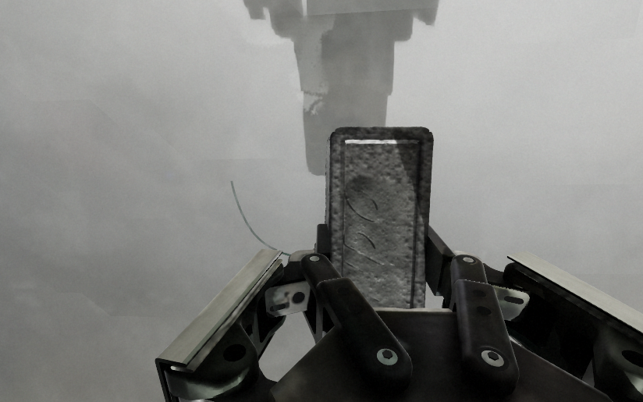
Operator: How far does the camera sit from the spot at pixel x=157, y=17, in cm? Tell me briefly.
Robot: Maybe 22.9 cm.
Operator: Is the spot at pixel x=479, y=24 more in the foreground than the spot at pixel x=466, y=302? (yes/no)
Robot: No.
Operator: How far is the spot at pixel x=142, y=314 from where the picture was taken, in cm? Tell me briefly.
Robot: 28.3 cm or so.
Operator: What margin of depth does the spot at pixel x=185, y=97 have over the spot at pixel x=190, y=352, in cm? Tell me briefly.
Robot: About 16.7 cm further away.
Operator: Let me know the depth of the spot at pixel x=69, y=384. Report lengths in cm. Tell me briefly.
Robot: Its depth is about 30.6 cm.
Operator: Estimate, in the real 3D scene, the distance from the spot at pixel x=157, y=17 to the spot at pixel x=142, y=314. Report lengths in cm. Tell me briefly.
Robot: I get 25.6 cm.
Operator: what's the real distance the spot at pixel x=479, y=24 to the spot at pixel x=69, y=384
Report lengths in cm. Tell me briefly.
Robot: Looks like 50.3 cm.
